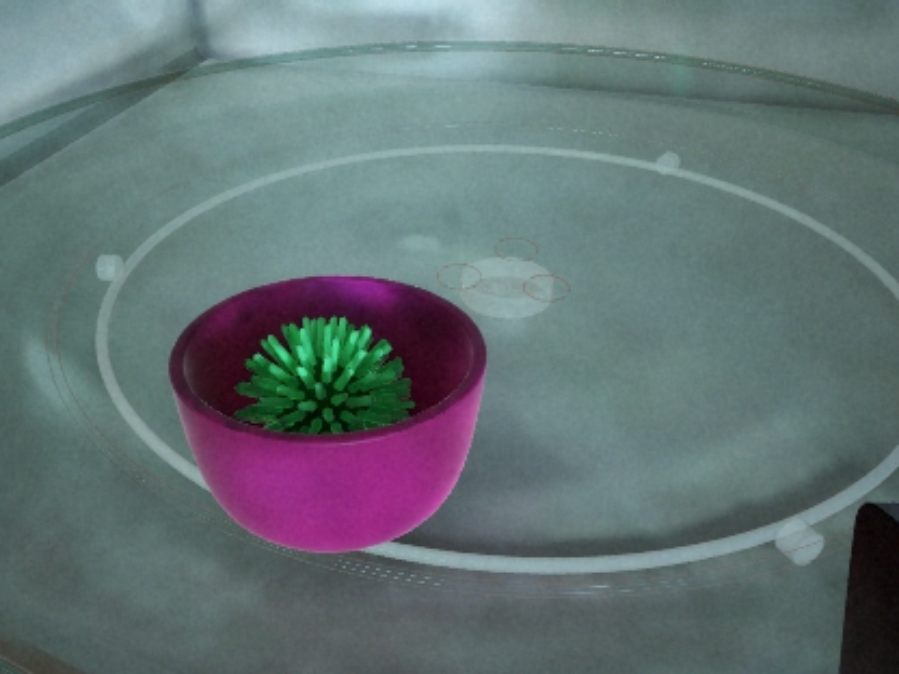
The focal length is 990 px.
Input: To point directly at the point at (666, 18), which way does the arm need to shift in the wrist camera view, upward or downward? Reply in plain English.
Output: Needs to go up.
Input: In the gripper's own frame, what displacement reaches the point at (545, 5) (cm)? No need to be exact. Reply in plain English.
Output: The gripper should go 6 centimetres to the right, 10 centimetres up and 38 centimetres forward.
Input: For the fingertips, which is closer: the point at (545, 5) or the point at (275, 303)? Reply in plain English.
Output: Should be the point at (275, 303).
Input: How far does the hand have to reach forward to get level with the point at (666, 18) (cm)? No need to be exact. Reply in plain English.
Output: About 37 centimetres.
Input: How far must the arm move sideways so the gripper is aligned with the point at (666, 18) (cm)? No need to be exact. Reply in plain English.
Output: 12 centimetres to the right, roughly.
